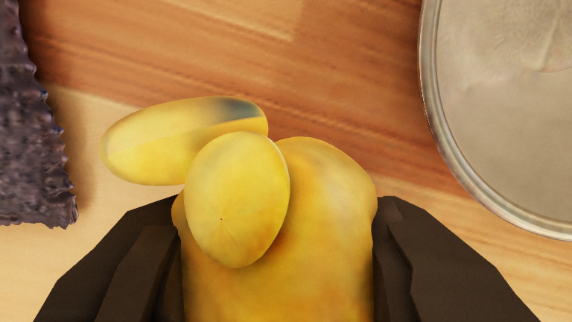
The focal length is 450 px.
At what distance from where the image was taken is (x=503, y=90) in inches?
4.85

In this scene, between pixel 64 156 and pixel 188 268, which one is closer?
pixel 188 268

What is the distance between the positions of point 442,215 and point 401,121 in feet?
0.113

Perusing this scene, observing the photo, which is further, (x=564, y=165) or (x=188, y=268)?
(x=564, y=165)

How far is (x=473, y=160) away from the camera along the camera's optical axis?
10.7 cm

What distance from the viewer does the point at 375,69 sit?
123 millimetres

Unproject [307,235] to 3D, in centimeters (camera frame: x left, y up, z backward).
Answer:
(-0.3, -1.1, -6.5)

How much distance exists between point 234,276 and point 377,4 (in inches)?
3.28

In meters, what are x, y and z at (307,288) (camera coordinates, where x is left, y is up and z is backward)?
(-0.003, -0.019, -0.066)

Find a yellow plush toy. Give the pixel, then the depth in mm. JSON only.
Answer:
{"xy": [275, 235], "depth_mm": 60}

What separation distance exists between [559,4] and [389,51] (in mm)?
46

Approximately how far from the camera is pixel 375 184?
13.5 centimetres

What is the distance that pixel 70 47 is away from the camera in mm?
117

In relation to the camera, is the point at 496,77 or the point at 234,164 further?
the point at 496,77

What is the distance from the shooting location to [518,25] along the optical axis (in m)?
0.119

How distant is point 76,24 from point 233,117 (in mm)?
68

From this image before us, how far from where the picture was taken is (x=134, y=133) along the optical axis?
0.214ft

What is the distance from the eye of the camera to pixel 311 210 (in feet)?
0.215
